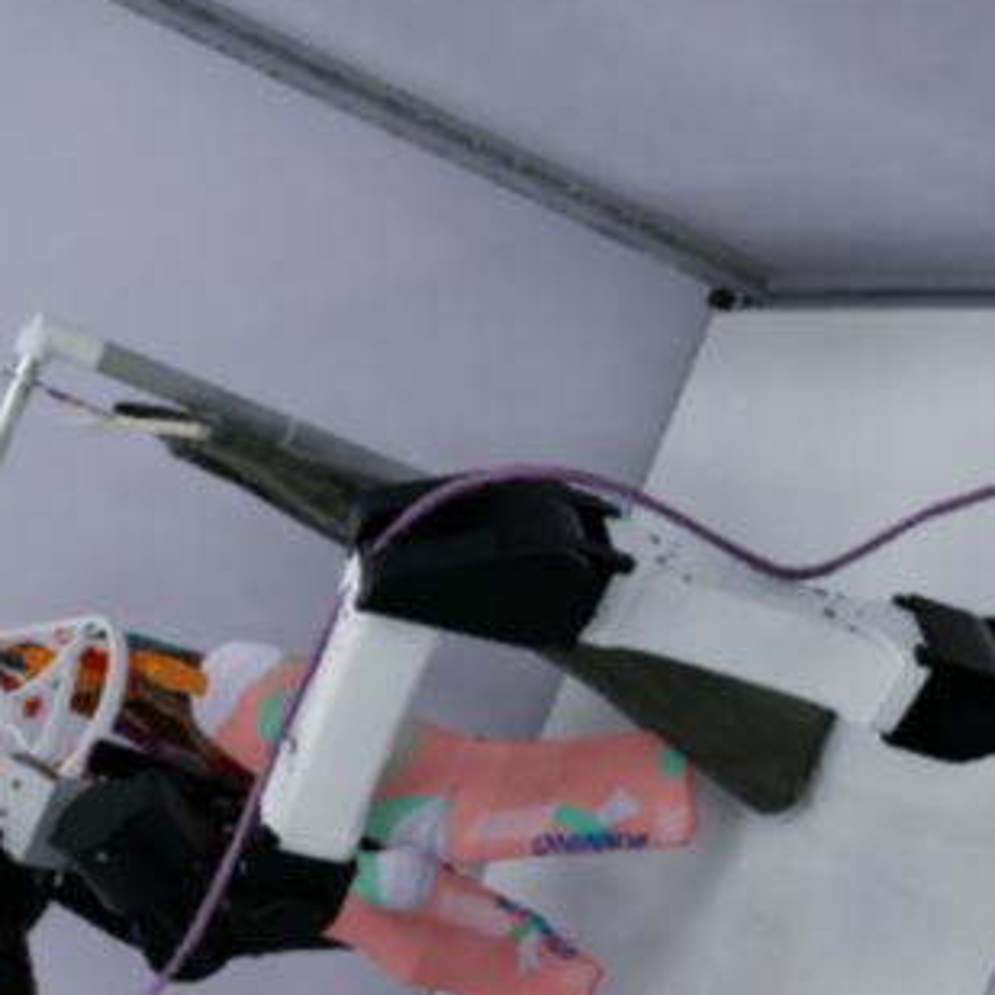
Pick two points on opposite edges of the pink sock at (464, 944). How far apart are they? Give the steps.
Real size ≈ 8.2 cm
Edges: (440, 991), (492, 891)
Size in pixels = √((492 − 440)² + (991 − 891)²) = 113 px
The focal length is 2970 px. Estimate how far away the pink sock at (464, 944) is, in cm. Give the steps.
Distance from the camera = focal length × real size / size in pixels = 2970 × 8.2 / 113 = 215.5 cm
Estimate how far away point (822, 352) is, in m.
2.242
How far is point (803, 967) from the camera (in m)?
1.949
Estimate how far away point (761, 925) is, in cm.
201.6
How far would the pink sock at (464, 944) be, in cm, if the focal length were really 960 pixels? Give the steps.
Distance from the camera = focal length × real size / size in pixels = 960 × 8.2 / 113 = 69.7 cm
